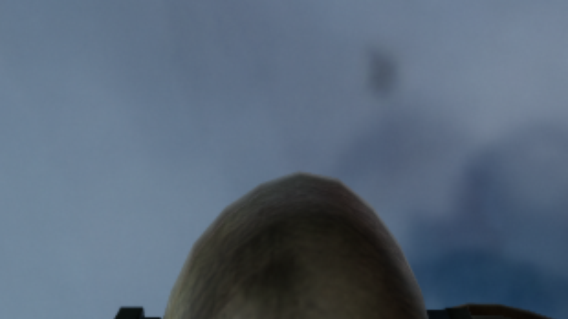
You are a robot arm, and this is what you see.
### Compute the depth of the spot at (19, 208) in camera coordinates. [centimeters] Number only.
15.6

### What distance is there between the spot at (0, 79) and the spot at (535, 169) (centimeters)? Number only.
12.1

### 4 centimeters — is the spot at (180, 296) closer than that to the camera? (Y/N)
N

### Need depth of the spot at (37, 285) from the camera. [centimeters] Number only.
16.3

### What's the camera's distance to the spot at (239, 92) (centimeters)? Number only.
14.3

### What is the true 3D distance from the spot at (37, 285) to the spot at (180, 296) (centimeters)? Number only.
8.8

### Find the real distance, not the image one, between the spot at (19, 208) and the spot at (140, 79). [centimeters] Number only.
4.4

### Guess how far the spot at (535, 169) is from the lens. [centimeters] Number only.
14.6

